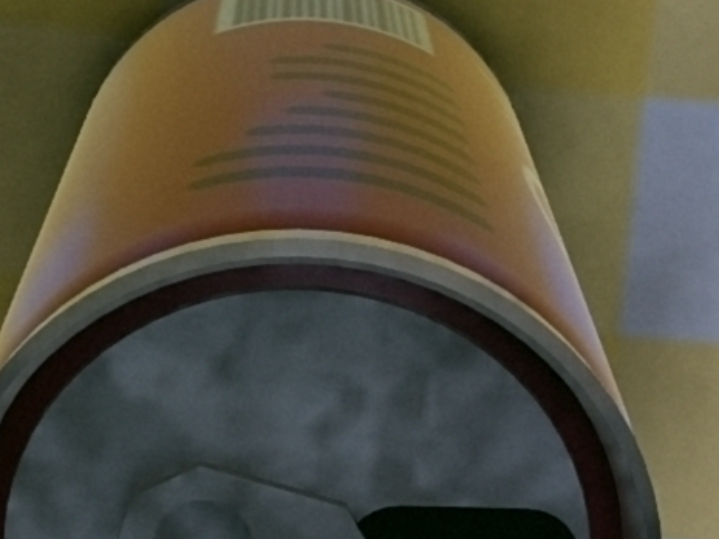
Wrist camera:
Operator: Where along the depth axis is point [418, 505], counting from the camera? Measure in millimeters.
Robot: roughly 129 millimeters
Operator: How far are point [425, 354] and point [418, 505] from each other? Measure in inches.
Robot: roughly 0.5 inches
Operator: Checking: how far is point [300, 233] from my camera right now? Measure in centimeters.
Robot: roughly 12.0 centimeters
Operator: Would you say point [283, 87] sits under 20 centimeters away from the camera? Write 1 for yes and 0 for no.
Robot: 1
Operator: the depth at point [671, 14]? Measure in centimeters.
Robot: roughly 20.3 centimeters
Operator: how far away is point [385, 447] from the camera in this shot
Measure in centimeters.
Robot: roughly 12.7 centimeters
